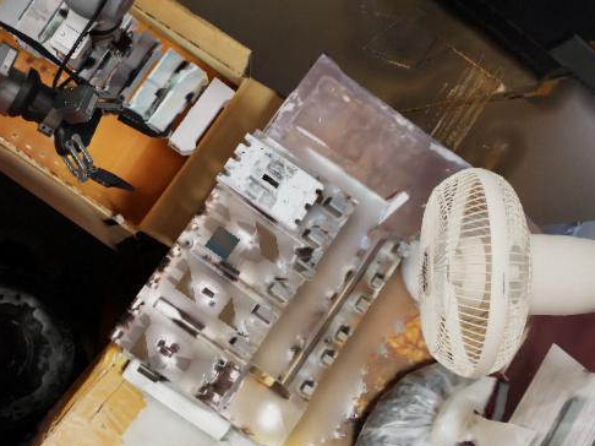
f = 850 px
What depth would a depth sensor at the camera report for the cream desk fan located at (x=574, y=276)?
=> It's roughly 1.06 m from the lens.
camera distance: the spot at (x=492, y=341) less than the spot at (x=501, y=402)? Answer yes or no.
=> Yes.
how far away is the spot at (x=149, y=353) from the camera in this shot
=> 1.20 m, roughly.
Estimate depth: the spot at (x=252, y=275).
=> 1.22 m.
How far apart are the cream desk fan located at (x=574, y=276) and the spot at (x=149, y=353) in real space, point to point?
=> 0.58 m
